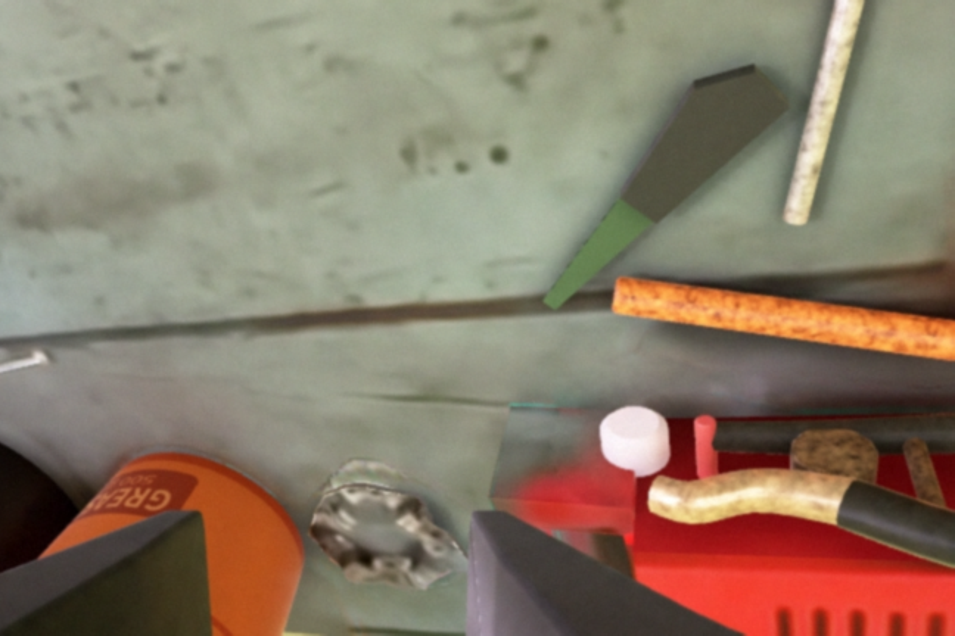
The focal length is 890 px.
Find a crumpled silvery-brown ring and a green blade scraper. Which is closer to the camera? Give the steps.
Crumpled silvery-brown ring: pixel (364, 548), depth ~ 37.3 cm
Green blade scraper: pixel (705, 143), depth ~ 23.8 cm
Compare the depths: 23.8 < 37.3
Closer to the camera: green blade scraper
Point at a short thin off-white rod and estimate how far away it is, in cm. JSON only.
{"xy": [806, 164], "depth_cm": 23.5}
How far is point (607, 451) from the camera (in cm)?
28.1
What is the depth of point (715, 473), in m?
0.270
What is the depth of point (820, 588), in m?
0.244
